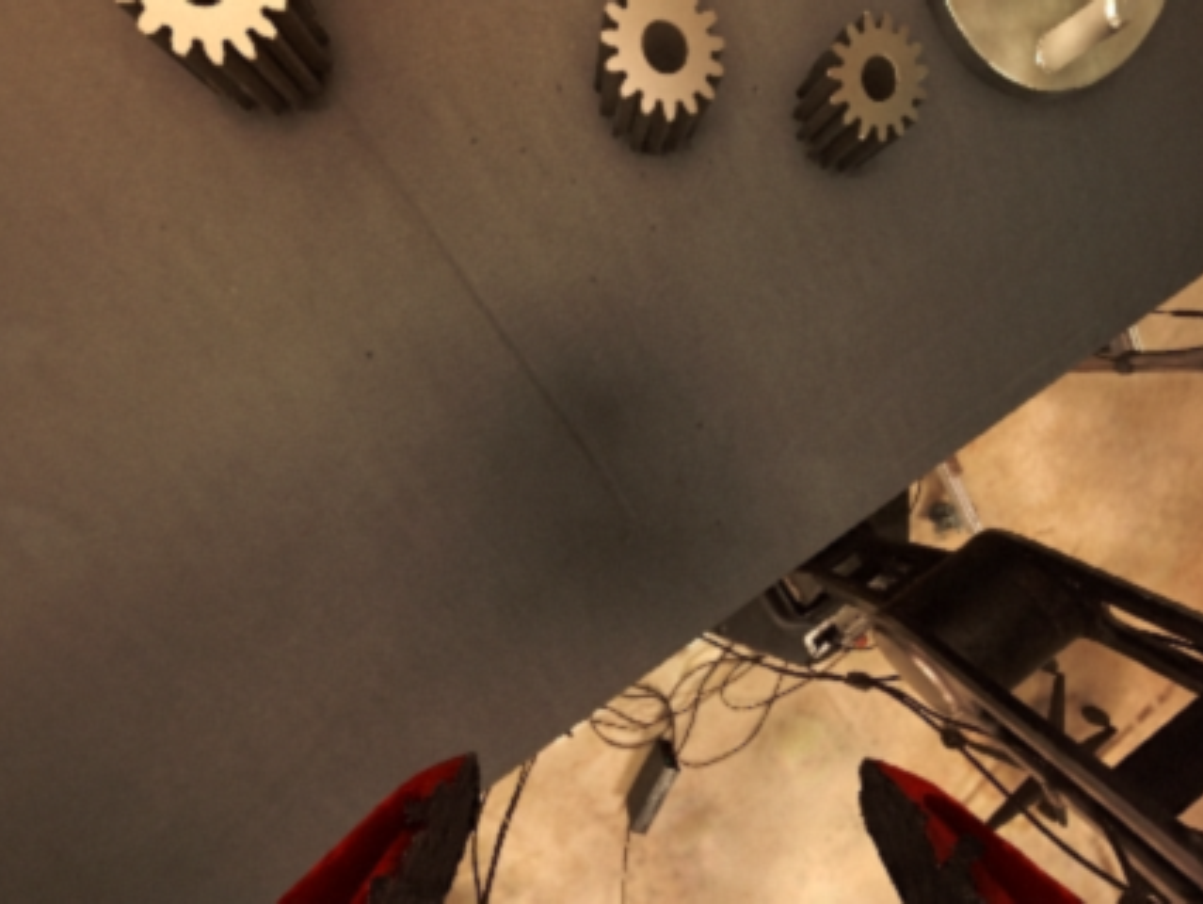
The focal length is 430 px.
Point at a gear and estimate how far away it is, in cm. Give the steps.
Location: (876, 94)
Edge pixels: (819, 59), (904, 129)
Apparent size = sqrt((904 - 819)^2 + (129 - 59)^2) = 110 px
Real size: about 4.1 cm
Depth = focal length * real size / apparent size = 430 * 4.1 / 110 = 16.0 cm
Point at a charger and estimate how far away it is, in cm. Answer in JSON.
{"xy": [639, 809], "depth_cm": 118.2}
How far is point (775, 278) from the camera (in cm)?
18.8
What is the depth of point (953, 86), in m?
0.192
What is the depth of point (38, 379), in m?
0.141
